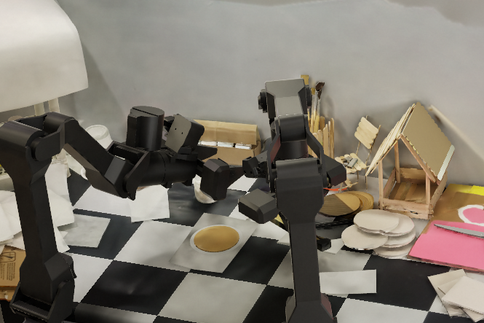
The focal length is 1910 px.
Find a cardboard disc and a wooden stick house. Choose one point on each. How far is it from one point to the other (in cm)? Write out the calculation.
Cardboard disc: at (343, 206), depth ~ 332.8 cm
Wooden stick house: at (425, 133), depth ~ 329.3 cm
Offset in the image plane ~ 19.1 cm
Depth offset = 332.8 - 329.3 = 3.5 cm
Distance = sqrt(offset in the image plane**2 + depth offset**2) = sqrt(19.1**2 + 3.5**2) = 19.4 cm
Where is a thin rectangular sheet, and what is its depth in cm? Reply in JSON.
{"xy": [188, 251], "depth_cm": 326.4}
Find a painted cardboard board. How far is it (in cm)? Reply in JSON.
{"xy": [480, 207], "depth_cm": 331.5}
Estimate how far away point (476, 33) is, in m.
3.24
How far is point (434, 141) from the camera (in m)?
3.30
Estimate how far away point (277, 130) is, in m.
2.78
